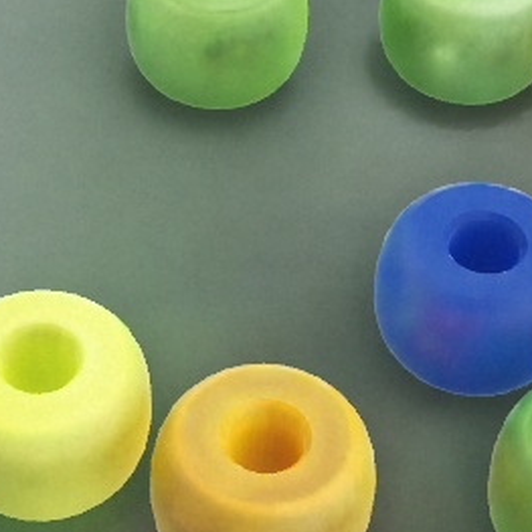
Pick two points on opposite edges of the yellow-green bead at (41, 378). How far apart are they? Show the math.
Real size ≈ 2.9 cm
Endpoints: (41, 291), (41, 519)
Size in pixels = 519 − 291 = 228 px
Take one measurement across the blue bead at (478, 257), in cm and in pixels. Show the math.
Real size ≈ 3.0 cm
Endpoints: (478, 182), (478, 395)
Size in pixels = 395 − 182 = 213 px
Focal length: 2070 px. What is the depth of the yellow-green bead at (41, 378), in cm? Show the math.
Distance from the camera = focal length × real size ÷ size in pixels = 2070 × 2.9 ÷ 228 = 26.3 cm
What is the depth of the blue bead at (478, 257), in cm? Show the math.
Distance from the camera = focal length × real size ÷ size in pixels = 2070 × 3.0 ÷ 213 = 29.2 cm
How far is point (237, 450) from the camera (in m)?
0.27
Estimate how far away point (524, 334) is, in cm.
27.5
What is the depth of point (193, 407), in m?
0.26
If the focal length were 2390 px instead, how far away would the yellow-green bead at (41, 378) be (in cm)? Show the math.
Distance from the camera = focal length × real size ÷ size in pixels = 2390 × 2.9 ÷ 228 = 30.4 cm
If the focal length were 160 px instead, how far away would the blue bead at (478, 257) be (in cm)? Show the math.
Distance from the camera = focal length × real size ÷ size in pixels = 160 × 3.0 ÷ 213 = 2.3 cm
